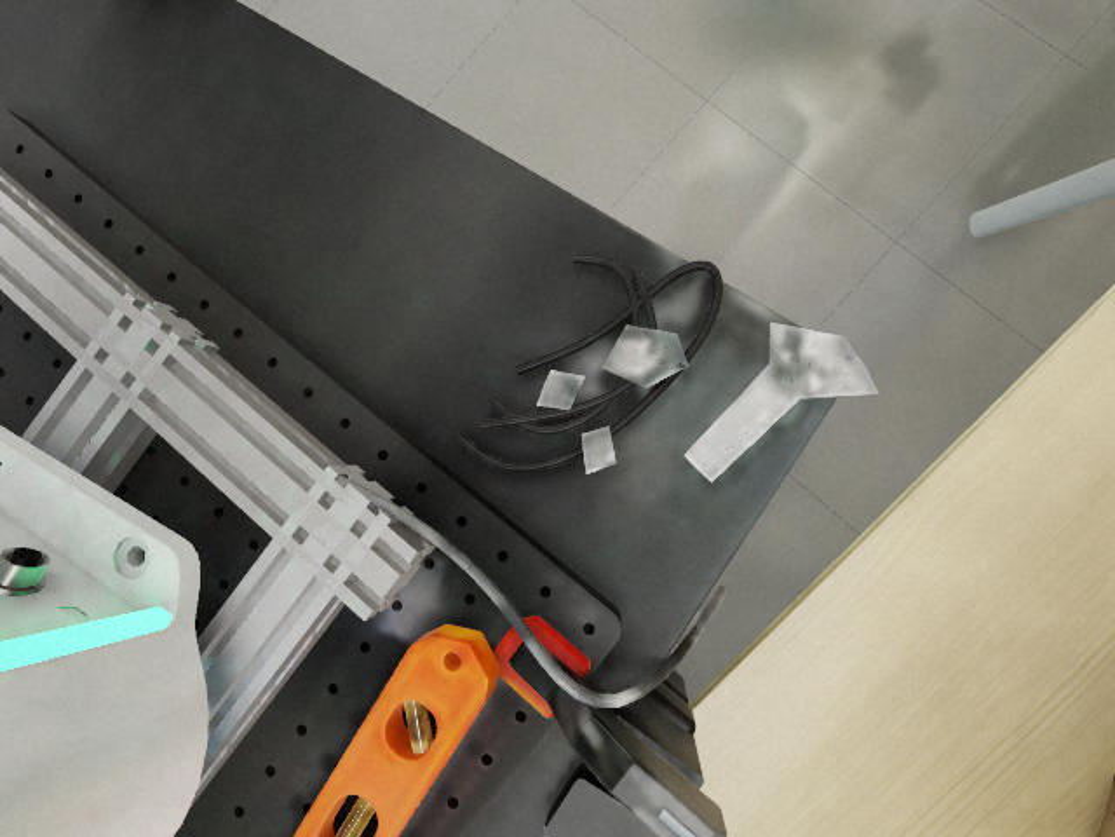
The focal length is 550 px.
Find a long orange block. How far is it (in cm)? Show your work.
Location: (368, 769)
Opposite edges: (364, 720), (442, 768)
Size in the image = √((442 − 364)² + (768 − 720)²) = 92 px
True size ≈ 3.9 cm
Distance = focal length × true size / size in the image = 550 × 3.9 / 92 = 23.3 cm
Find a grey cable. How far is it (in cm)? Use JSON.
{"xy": [530, 640], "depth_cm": 22.6}
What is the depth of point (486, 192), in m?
0.28
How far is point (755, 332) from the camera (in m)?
0.26
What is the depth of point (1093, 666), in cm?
33.9
